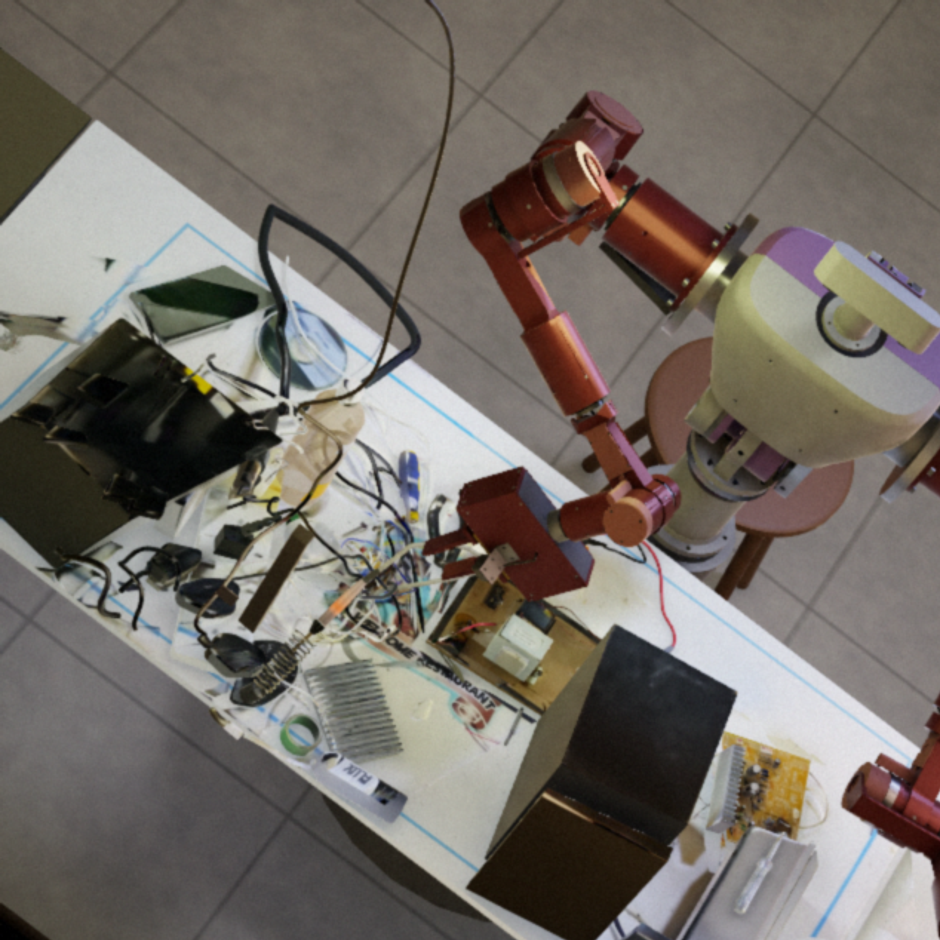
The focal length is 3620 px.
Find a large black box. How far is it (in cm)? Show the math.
Location: (550, 841)
Opposite edges: (535, 924), (673, 655)
Span in pixels = √((673 − 535)² + (924 − 655)²) = 302 px
True span ≈ 35.6 cm
Depth = focal length × true span / span in pixels = 3620 × 35.6 / 302 = 426.7 cm
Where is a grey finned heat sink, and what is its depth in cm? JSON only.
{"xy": [365, 718], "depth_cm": 432.8}
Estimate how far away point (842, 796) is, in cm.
442.1
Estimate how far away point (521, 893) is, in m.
4.238
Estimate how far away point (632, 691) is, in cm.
421.6
